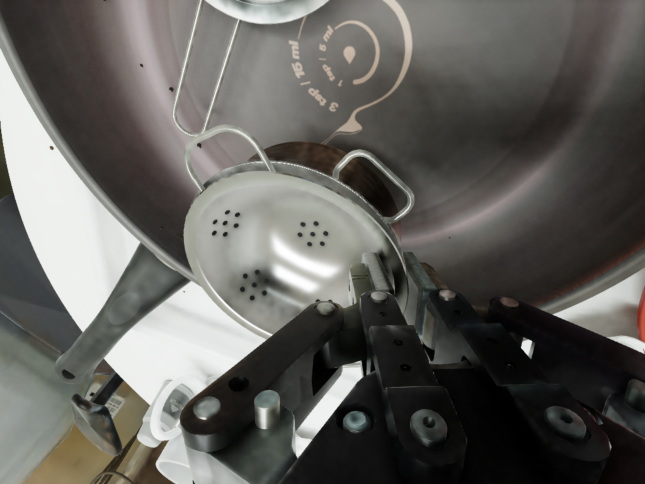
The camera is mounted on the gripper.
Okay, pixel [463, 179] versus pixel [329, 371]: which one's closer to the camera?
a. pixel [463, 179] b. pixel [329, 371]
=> b. pixel [329, 371]
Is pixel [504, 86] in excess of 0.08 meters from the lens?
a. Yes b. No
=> a. Yes
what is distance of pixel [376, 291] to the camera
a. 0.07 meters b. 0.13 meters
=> b. 0.13 meters
